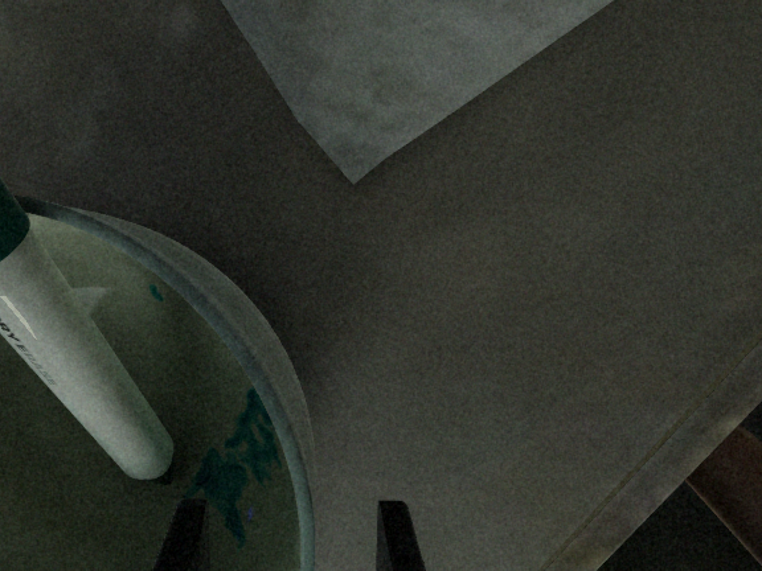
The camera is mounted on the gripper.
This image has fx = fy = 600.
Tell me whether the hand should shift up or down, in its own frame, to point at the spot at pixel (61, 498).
Down.
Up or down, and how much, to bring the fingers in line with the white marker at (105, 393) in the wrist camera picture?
0.029 m up.
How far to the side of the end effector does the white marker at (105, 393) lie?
0.049 m to the left.
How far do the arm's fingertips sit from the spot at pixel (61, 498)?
0.112 m.
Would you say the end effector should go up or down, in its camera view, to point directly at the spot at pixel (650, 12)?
Up.
